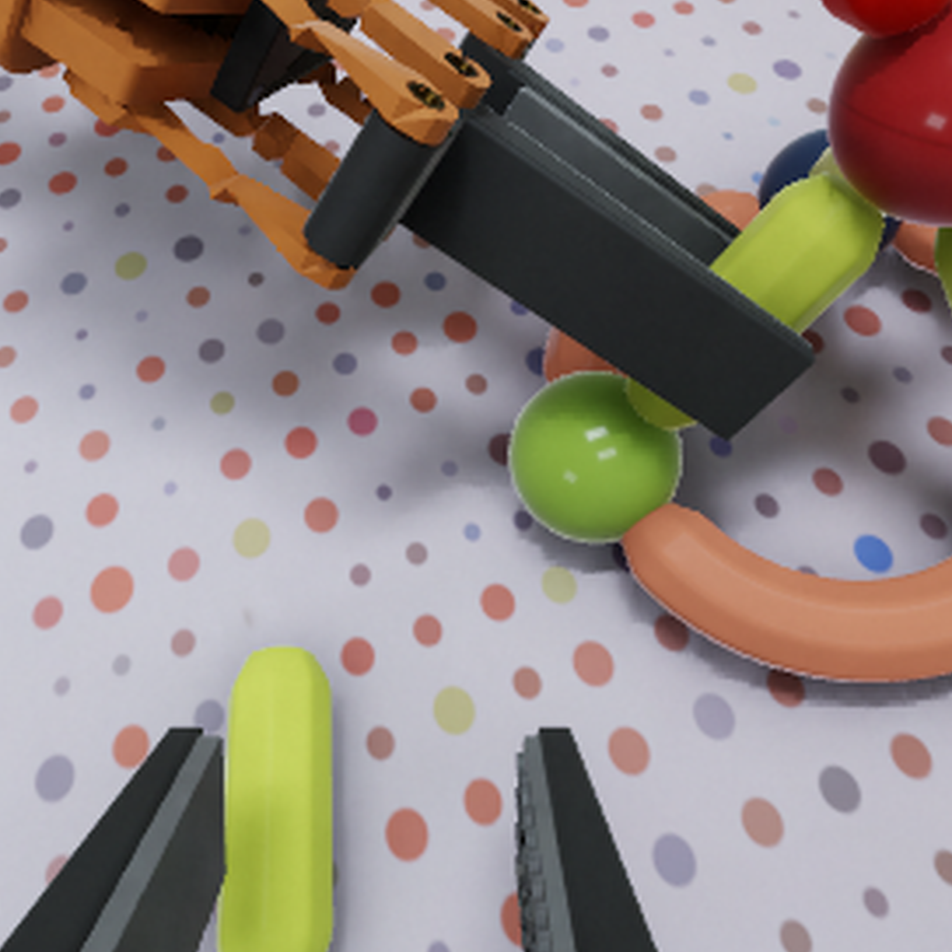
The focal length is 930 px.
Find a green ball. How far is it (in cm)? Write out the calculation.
Position in the image: (596, 442)
Edges: (530, 399), (645, 514)
Size in the image = √((645 - 530)² + (514 - 399)²) = 163 px
True size ≈ 3.1 cm
Depth = focal length · true size / size in the image = 930 · 3.1 / 163 = 17.7 cm
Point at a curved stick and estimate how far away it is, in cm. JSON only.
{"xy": [925, 631], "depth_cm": 16.1}
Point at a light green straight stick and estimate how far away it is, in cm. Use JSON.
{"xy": [271, 719], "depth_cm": 16.2}
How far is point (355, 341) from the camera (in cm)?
23.1
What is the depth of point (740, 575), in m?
0.17
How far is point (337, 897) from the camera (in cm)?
16.3
